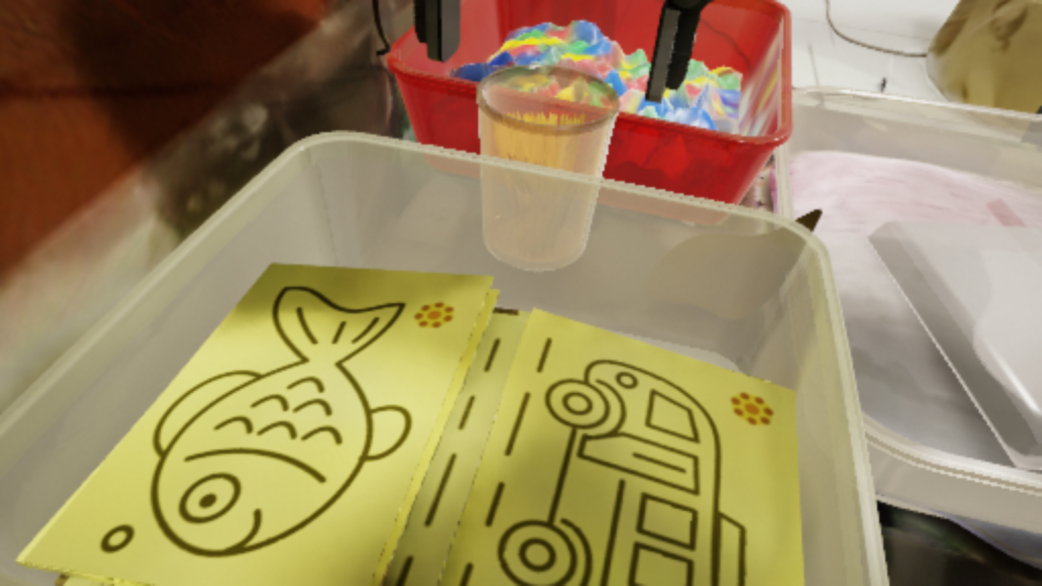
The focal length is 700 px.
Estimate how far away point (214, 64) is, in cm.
24.8
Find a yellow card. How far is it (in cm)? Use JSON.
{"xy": [493, 294], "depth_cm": 23.5}
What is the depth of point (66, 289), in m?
0.182
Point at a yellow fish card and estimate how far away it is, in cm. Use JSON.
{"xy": [308, 422], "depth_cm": 18.9}
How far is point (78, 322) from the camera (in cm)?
19.4
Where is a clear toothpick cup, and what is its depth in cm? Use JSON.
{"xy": [522, 90], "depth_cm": 31.8}
